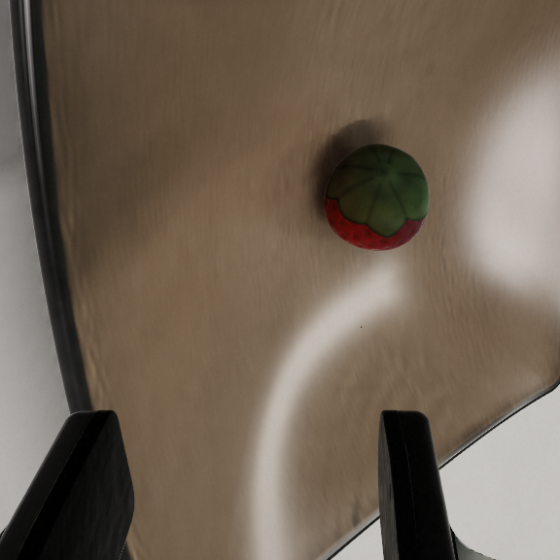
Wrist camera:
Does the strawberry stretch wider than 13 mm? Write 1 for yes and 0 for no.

1

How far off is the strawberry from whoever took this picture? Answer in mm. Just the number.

195

